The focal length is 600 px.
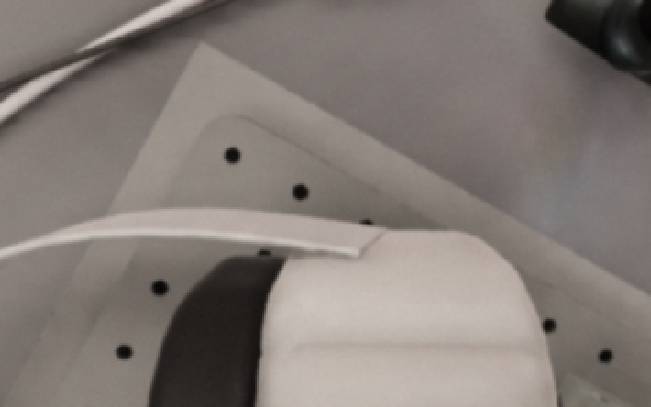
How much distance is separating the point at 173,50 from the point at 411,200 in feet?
0.320

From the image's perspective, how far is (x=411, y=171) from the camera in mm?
212

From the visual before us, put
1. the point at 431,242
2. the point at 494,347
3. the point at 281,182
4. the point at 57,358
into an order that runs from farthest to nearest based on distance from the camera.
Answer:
the point at 57,358 → the point at 281,182 → the point at 431,242 → the point at 494,347

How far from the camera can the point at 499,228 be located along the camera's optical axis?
0.710 feet

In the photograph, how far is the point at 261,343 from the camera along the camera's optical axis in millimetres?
114

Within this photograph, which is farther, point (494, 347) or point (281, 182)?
point (281, 182)

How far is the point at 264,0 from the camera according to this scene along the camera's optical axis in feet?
0.661

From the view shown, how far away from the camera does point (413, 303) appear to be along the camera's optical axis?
109mm

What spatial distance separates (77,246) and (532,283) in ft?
0.526

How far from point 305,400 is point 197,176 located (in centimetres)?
11.3

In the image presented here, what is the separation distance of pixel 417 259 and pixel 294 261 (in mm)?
25

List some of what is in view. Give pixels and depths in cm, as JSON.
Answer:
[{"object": "headset", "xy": [305, 347], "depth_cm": 10.7}]

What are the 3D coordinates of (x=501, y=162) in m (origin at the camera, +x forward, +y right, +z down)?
(0.213, 0.064, -0.015)

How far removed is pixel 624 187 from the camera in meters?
0.217

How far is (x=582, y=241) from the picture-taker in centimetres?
22.0

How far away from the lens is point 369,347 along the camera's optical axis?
107 millimetres

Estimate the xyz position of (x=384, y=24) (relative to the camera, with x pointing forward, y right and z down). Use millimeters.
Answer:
(204, 20, -62)

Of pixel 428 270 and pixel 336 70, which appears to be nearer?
pixel 428 270
